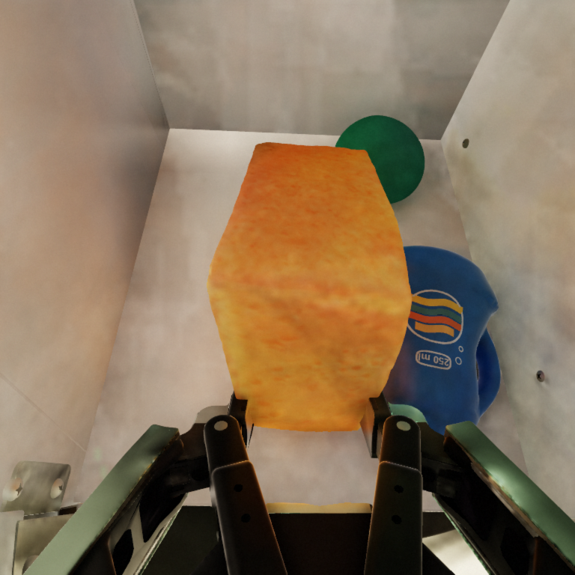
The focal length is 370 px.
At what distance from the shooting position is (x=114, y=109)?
21.7 cm

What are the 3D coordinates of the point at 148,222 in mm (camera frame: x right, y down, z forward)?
(-102, -47, 273)

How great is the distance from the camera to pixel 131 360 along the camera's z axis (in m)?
0.22

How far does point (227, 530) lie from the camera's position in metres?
0.09

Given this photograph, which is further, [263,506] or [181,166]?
[181,166]

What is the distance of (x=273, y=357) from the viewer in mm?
127

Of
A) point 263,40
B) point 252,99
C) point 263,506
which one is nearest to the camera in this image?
point 263,506

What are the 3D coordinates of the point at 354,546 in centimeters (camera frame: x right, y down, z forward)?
(1.6, 6.3, 9.1)

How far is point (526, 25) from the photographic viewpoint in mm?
216

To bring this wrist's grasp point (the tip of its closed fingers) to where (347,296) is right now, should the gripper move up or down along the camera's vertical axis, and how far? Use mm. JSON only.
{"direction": "up", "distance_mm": 40}

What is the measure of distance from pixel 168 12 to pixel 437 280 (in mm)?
239

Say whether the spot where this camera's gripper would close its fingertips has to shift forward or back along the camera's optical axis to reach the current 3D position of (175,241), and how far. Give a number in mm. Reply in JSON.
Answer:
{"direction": "forward", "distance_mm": 91}

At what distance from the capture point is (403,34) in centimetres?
25.2

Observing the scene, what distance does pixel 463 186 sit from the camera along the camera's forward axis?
284 millimetres

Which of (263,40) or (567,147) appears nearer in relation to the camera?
(567,147)

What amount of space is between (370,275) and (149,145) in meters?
0.23

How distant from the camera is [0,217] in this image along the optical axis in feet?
0.43

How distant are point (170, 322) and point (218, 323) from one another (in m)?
0.13

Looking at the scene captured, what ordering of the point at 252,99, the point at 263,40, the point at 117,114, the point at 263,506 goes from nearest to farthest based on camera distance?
the point at 263,506 → the point at 117,114 → the point at 263,40 → the point at 252,99

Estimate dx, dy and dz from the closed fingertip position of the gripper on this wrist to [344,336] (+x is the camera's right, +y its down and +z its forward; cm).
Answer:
(1.0, -2.7, -5.6)

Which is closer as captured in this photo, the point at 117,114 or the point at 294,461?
the point at 294,461

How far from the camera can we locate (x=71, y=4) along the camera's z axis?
0.17 metres

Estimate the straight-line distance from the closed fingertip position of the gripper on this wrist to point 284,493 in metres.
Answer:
0.07

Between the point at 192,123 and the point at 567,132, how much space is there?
26.4cm

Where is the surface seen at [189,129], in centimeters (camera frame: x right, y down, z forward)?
(-8.5, -13.7, 32.2)

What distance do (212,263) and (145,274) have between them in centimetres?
16.2

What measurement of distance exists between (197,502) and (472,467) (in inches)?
5.47
